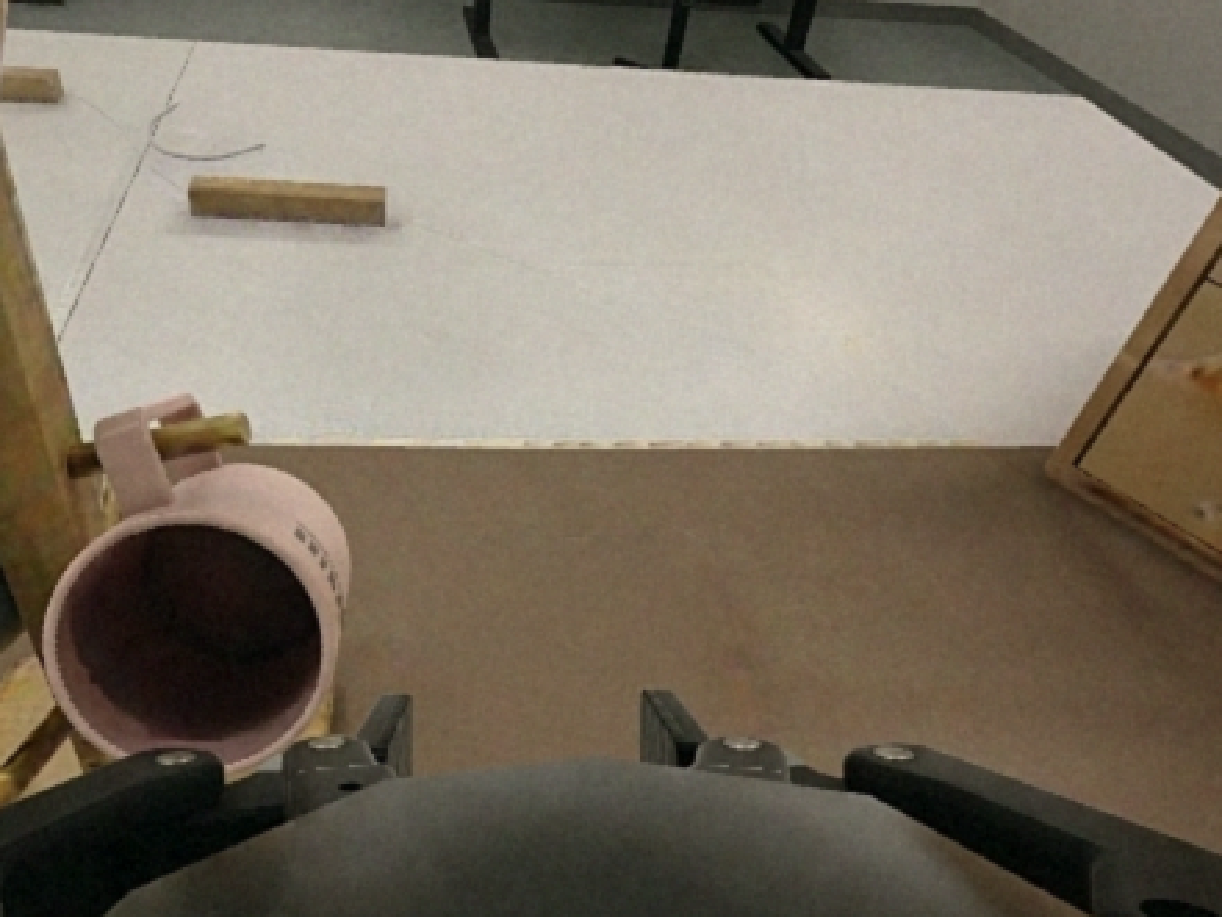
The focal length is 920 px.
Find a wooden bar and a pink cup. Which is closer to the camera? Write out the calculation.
Wooden bar: pixel (234, 195), depth ≈ 82.7 cm
Pink cup: pixel (142, 669), depth ≈ 30.7 cm
Comparison: 30.7 < 82.7
Closer to the camera: pink cup
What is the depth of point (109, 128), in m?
0.962
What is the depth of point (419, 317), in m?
0.753
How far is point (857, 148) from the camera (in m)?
1.111
